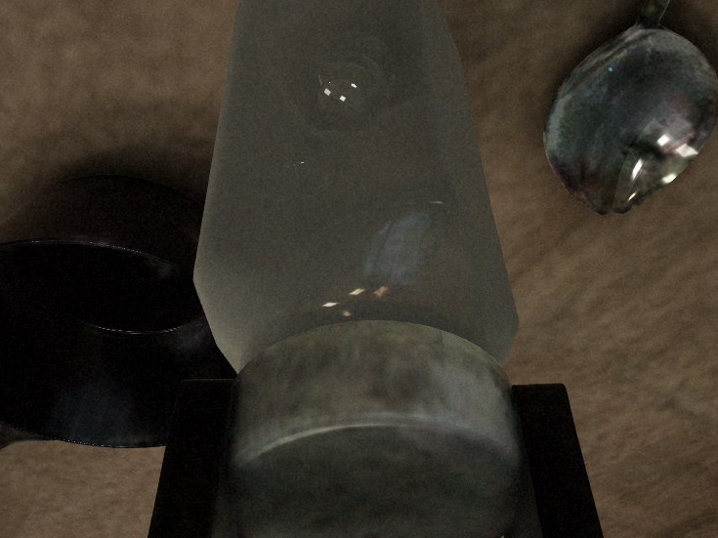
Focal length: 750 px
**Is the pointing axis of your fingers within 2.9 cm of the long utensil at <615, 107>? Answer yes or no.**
No

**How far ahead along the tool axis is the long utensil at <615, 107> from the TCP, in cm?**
9 cm

